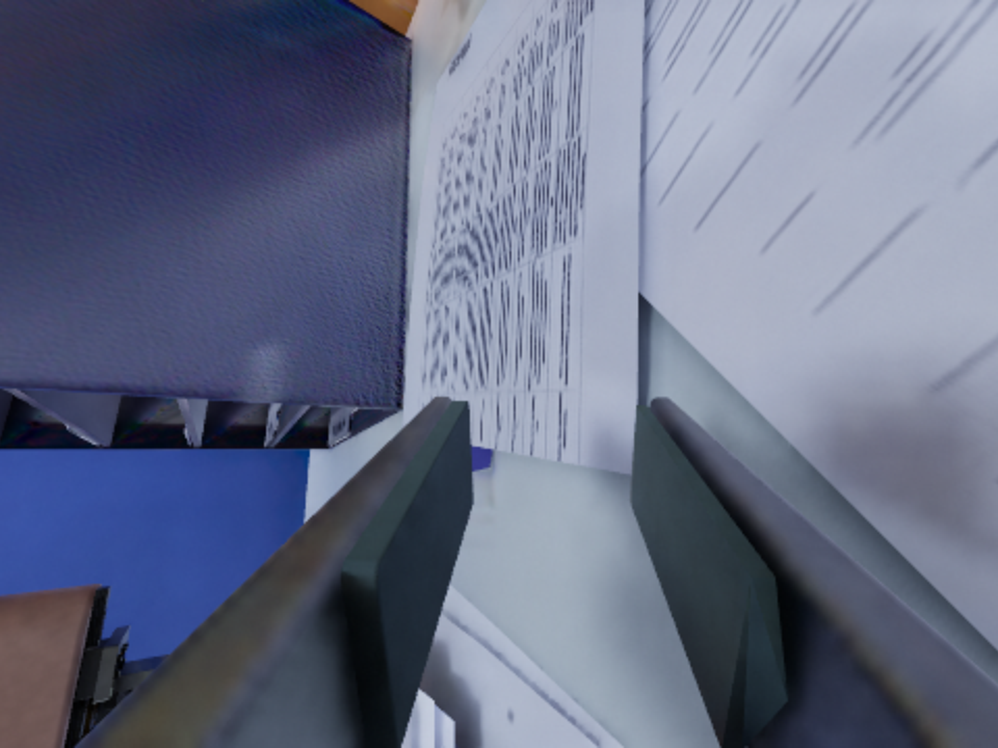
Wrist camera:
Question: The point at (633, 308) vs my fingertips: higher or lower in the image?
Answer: Higher.

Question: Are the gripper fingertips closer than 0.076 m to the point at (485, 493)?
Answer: No.

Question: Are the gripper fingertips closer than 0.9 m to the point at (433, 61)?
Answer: Yes.

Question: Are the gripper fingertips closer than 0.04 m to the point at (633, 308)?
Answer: No.

